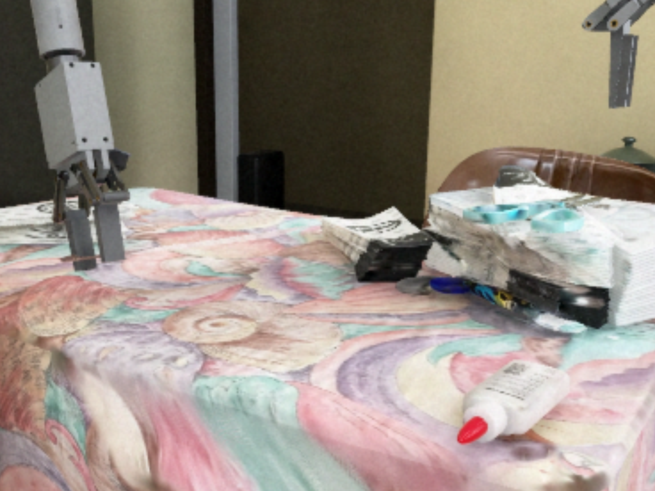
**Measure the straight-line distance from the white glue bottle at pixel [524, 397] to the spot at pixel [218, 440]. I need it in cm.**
approx 26.6 centimeters

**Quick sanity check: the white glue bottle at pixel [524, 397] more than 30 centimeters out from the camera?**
yes

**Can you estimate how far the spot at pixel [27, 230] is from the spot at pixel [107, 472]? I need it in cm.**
That's roughly 52.7 centimeters.

